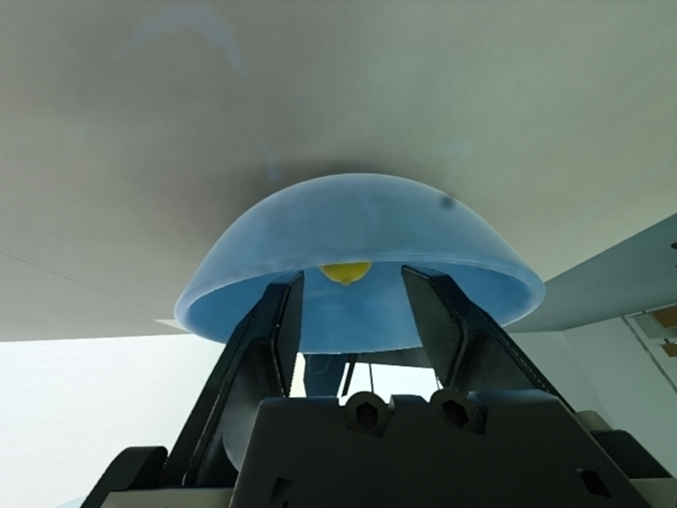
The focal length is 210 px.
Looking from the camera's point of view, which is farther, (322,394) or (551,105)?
(322,394)

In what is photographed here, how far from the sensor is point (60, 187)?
0.300ft

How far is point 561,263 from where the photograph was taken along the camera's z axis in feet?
0.559

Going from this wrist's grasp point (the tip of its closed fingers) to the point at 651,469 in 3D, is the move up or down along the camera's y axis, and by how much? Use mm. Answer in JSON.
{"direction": "down", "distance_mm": 22}

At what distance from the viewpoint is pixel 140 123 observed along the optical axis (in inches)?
2.81

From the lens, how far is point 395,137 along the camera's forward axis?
0.078 meters

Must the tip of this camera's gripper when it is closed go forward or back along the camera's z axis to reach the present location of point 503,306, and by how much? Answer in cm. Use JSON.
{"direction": "back", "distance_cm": 1.8}

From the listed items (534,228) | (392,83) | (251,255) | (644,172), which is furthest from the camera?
(534,228)

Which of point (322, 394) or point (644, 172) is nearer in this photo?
point (644, 172)

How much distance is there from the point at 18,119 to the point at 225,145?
2.44 inches

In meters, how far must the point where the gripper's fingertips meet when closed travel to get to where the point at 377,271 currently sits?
0.046

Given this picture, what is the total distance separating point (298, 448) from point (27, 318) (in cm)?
40.9

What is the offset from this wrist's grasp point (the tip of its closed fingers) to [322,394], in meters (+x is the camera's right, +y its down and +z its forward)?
(-0.114, 0.915, 1.300)

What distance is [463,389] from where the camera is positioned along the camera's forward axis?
63 mm

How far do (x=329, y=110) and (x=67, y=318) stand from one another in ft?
1.217

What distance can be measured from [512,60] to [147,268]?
218 millimetres

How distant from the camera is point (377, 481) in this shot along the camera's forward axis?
0.018 m

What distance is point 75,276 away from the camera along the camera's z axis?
0.159 meters

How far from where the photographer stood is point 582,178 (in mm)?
98

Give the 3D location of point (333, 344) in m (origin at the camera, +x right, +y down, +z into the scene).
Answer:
(-0.003, 0.063, 0.148)

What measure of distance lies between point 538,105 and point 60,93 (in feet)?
0.488

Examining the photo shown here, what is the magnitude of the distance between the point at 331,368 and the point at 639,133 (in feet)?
5.351

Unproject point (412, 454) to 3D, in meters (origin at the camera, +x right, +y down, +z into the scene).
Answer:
(0.007, 0.018, 0.020)

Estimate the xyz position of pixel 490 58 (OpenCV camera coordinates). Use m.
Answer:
(0.043, -0.055, 0.060)

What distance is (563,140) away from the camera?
3.22 inches

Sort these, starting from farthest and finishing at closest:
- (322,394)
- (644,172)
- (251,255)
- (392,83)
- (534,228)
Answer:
(322,394)
(534,228)
(644,172)
(392,83)
(251,255)

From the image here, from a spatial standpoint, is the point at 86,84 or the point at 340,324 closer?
the point at 86,84
